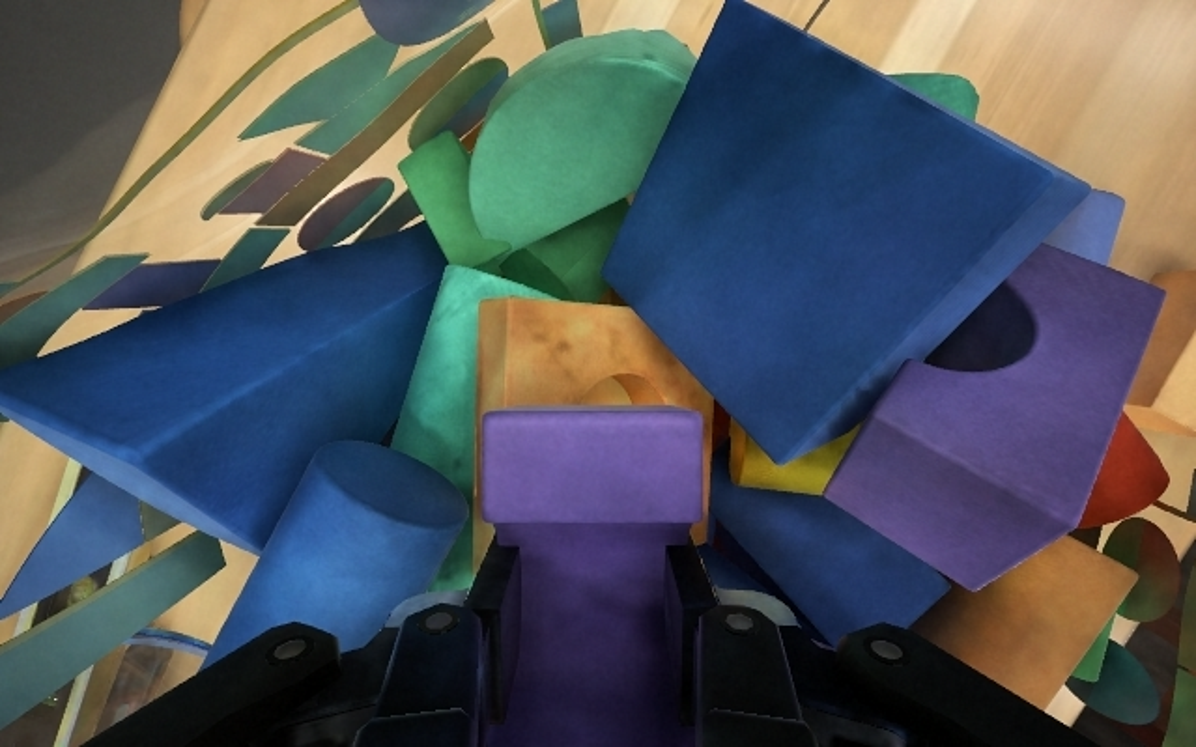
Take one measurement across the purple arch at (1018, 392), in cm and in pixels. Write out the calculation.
Actual span ≈ 8.3 cm
Edge pixels: (920, 558), (1096, 263)
Apparent span = √((1096 - 920)² + (558 - 263)²) = 344 px
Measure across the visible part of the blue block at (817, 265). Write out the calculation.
Actual span ≈ 7.4 cm
Edge pixels: (735, 420), (911, 89)
Apparent span = √((911 - 735)² + (420 - 89)²) = 375 px
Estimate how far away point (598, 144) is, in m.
0.14
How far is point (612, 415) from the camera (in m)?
0.09
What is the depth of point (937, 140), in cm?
9.5
